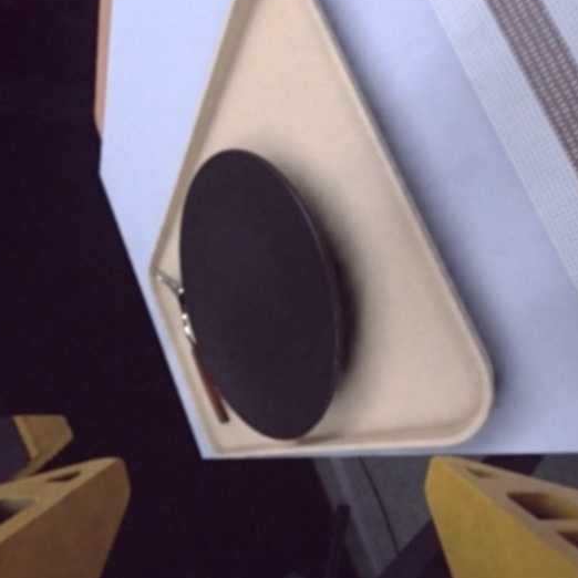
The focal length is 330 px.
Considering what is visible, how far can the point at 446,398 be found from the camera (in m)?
0.146

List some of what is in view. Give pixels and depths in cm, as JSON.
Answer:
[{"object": "black plate", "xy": [282, 287], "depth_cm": 22.0}, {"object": "fork", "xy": [216, 406], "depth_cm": 35.4}]

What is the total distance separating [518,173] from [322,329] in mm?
109

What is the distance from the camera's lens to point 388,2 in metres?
0.155

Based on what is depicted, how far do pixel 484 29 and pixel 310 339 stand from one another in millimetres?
151

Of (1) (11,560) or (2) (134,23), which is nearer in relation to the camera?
(1) (11,560)

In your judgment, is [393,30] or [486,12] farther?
[393,30]

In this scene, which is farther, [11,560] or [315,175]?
[315,175]

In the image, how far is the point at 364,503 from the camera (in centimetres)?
121.8

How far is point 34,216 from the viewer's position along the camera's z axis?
1319 mm

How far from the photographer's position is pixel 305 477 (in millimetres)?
1378

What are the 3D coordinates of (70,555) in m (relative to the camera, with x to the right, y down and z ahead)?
(-0.045, 0.055, 0.061)

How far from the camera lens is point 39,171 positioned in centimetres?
145.6

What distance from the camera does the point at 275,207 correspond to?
0.202m

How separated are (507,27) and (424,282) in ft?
0.292

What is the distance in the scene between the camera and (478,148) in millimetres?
131

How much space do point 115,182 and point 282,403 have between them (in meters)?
0.471

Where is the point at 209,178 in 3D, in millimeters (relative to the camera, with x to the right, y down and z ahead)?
(-55, -75, 251)
